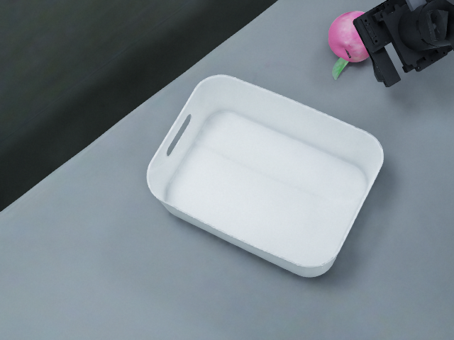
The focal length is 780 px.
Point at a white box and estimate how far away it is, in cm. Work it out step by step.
Pixel: (280, 150)
Endpoints: (172, 125), (357, 215)
Span in the image = sqrt((357 - 172)^2 + (215 - 125)^2) = 206 px
Actual span ≈ 28.7 cm
Distance from the camera = focal length * actual span / span in the image = 780 * 28.7 / 206 = 108.7 cm
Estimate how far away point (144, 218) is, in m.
1.108
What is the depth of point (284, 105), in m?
1.080
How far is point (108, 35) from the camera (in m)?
1.295
